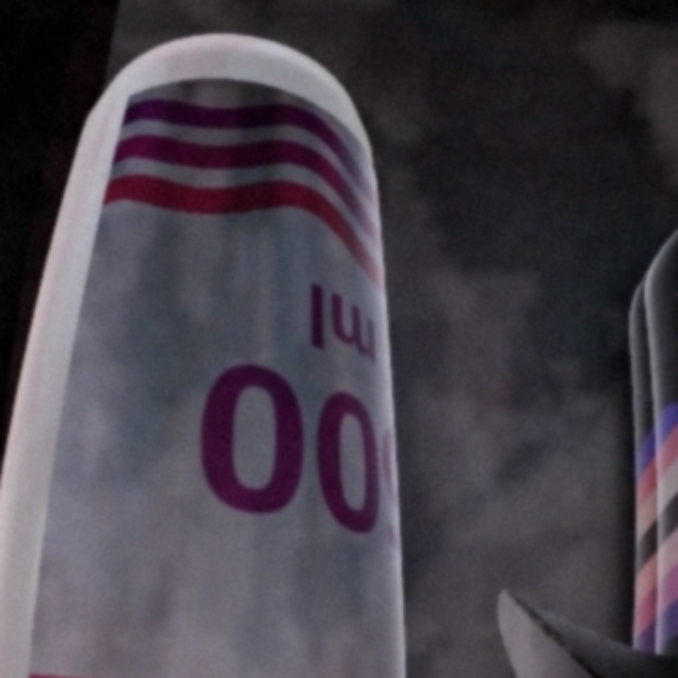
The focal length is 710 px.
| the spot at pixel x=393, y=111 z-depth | 7.9 in |
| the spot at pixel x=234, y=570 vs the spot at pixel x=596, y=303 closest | The spot at pixel x=234, y=570 |
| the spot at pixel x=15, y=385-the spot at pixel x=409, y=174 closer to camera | The spot at pixel x=15, y=385 |
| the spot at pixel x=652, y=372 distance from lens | 5.5 in |
